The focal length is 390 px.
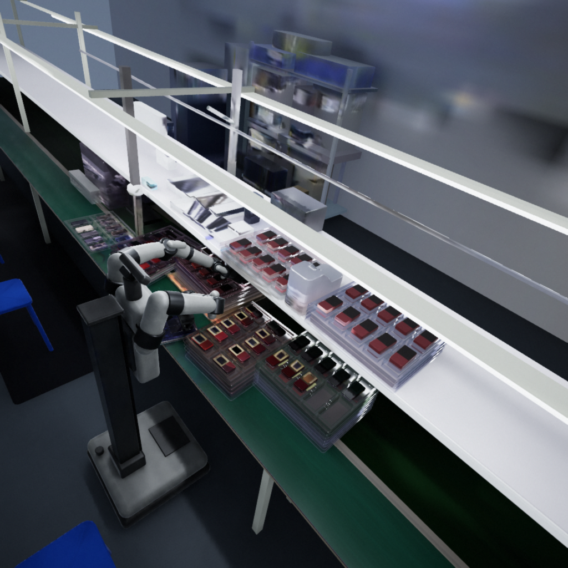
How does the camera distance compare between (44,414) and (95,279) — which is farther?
(95,279)

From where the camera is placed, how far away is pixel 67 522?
1.898 m

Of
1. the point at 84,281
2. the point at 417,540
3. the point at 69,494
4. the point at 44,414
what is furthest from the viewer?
the point at 84,281

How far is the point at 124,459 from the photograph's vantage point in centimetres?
188.1

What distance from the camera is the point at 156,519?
77.20 inches

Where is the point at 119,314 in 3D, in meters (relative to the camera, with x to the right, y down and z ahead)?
(-0.589, 0.108, 1.386)

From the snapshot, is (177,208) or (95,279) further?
(95,279)

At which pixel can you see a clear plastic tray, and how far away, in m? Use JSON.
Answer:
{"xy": [240, 367], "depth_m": 1.704}

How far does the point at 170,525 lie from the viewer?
1.948m

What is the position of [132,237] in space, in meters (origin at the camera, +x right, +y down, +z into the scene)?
(-1.018, -0.314, 2.596)

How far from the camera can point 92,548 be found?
1.455 meters

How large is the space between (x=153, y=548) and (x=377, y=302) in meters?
1.589

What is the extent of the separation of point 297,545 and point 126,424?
3.473ft

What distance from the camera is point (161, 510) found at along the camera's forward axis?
1.996 meters

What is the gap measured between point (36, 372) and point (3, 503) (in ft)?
2.743

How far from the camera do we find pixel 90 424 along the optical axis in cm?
231.8

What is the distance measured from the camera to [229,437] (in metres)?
2.366

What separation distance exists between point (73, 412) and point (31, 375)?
44.1cm
